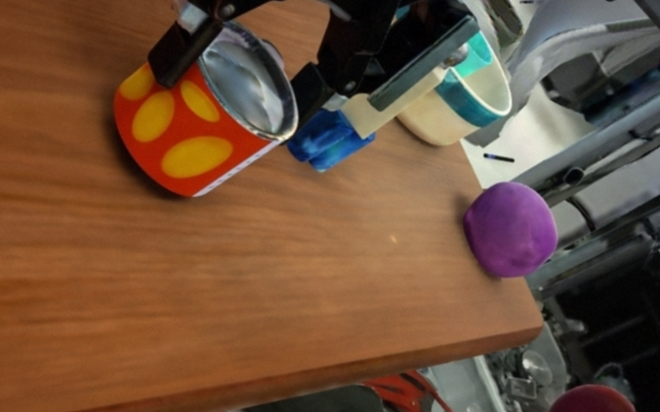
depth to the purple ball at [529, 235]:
622 mm
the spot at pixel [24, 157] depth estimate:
343 mm
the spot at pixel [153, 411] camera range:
338 mm
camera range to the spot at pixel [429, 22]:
389 mm
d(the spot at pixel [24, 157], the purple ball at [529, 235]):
386 mm
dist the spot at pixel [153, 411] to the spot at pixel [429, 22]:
204 mm
